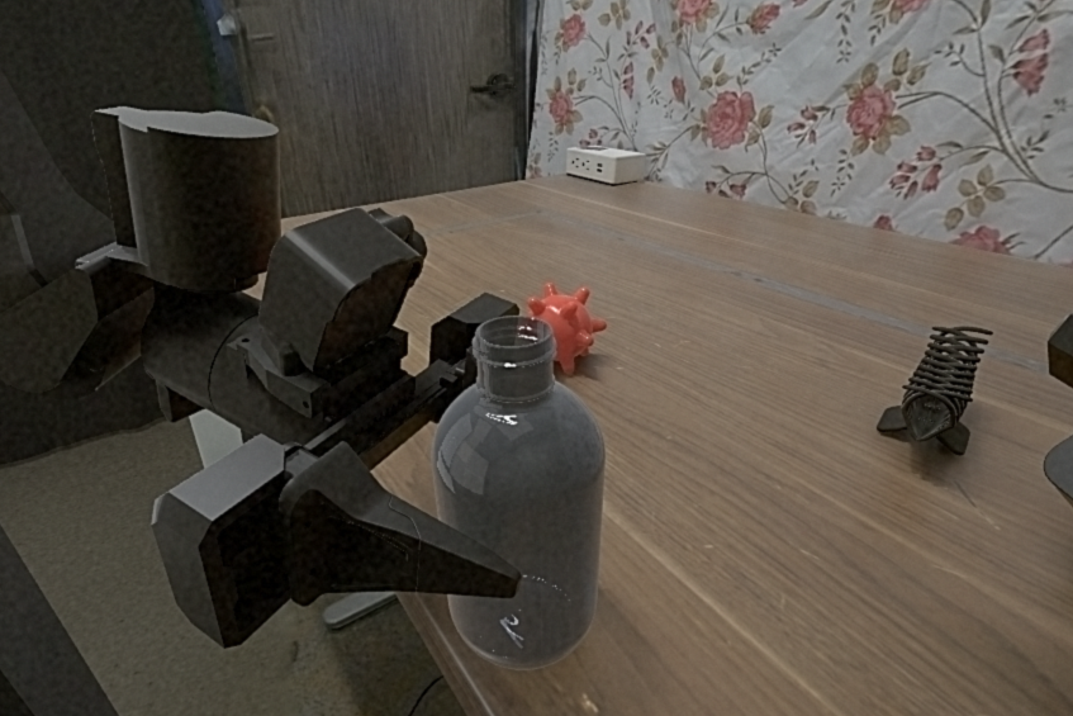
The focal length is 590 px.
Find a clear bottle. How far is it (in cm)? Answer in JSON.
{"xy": [520, 465], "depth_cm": 18.2}
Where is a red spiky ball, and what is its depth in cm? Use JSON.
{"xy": [561, 313], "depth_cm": 42.8}
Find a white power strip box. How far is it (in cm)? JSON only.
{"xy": [604, 159], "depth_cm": 101.7}
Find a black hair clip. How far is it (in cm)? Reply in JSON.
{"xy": [941, 389], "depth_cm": 31.3}
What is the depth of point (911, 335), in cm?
48.4
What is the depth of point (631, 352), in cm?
47.4
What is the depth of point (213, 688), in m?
1.18
